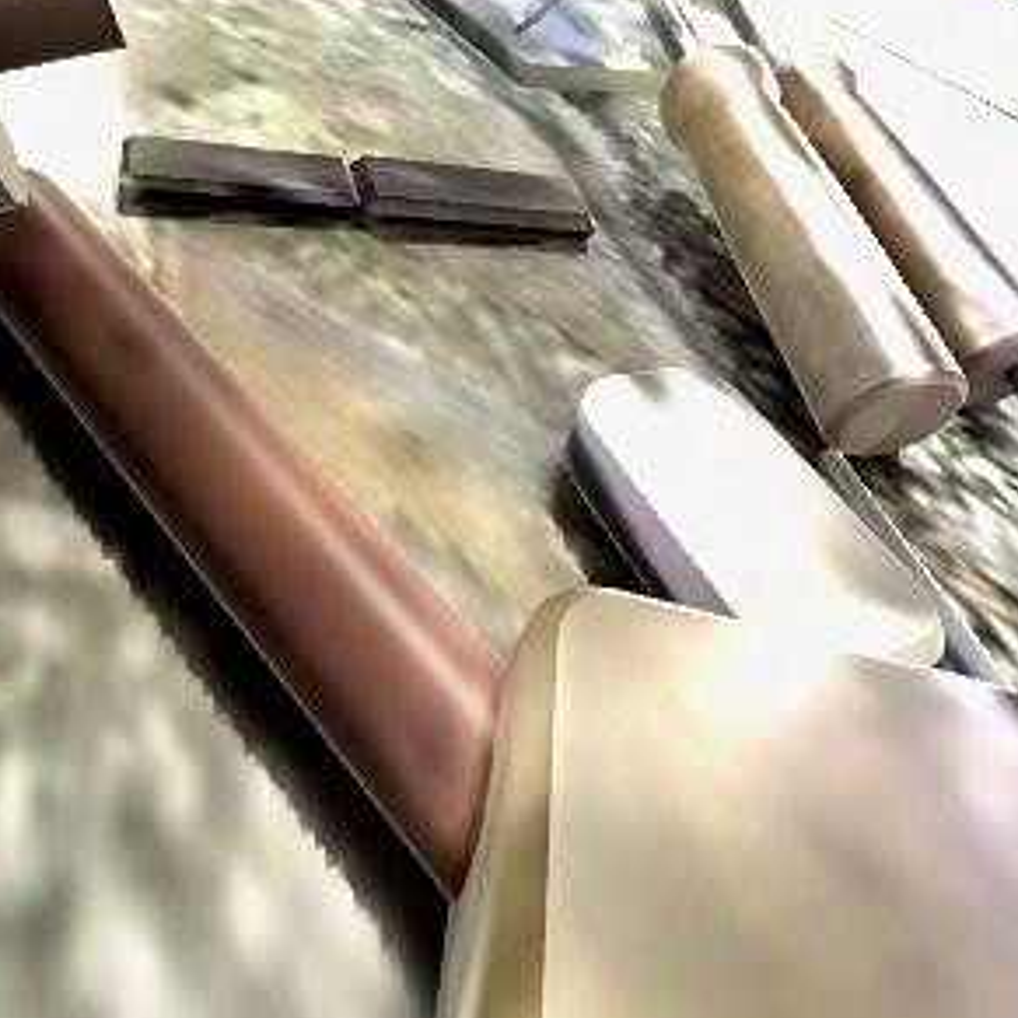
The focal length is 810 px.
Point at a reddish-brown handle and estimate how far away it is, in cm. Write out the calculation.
Position in the image: (169, 386)
Opposite edges: (192, 568), (321, 469)
Apparent span = sqrt((321 - 192)^2 + (568 - 469)^2) = 163 px
Real span: about 1.9 cm
Depth = focal length * real span / apparent span = 810 * 1.9 / 163 = 9.4 cm
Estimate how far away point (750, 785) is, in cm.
7.2
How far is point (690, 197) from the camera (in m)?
0.239
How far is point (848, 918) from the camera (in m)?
0.066
